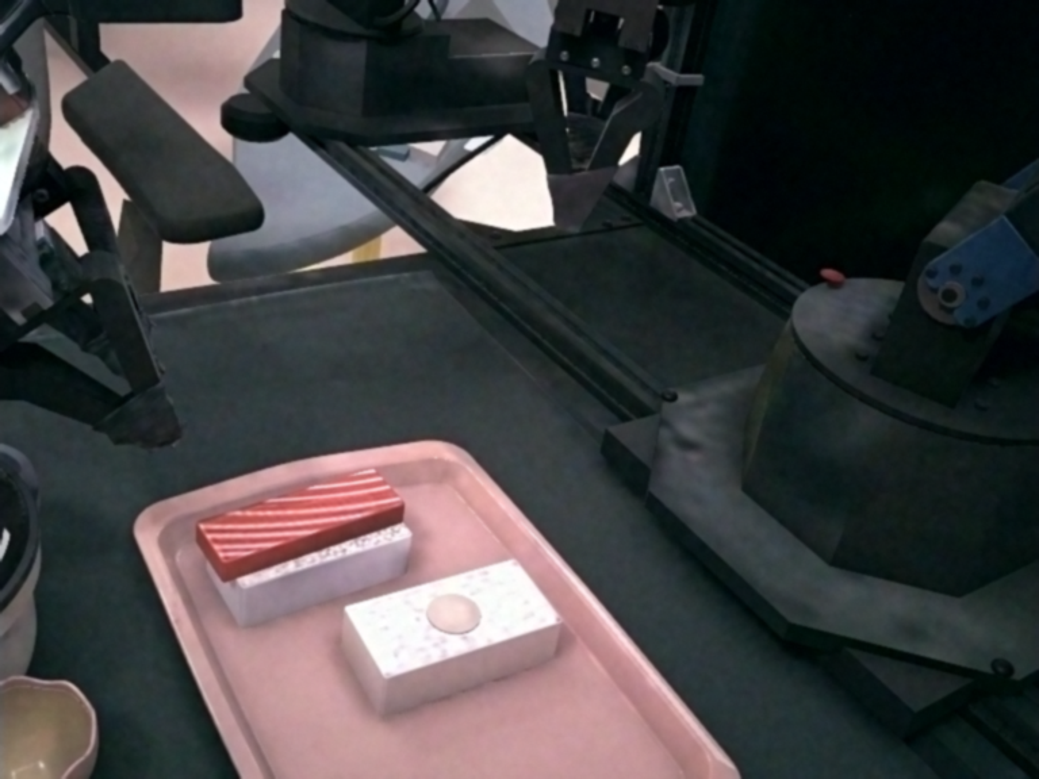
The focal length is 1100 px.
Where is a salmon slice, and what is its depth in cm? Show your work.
Location: (260, 522)
Edge pixels: (204, 553), (393, 491)
Span in the image = √((393 - 204)² + (553 - 491)²) = 199 px
Actual span ≈ 7.6 cm
Distance = focal length · actual span / span in the image = 1100 · 7.6 / 199 = 42.0 cm
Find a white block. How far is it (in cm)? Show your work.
Location: (462, 653)
Edge pixels: (351, 666), (547, 601)
Span in the image = √((547 - 351)² + (666 - 601)²) = 206 px
Actual span ≈ 7.5 cm
Distance = focal length · actual span / span in the image = 1100 · 7.5 / 206 = 40.0 cm
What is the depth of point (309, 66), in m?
0.777
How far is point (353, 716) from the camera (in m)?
0.378
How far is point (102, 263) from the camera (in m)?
0.328
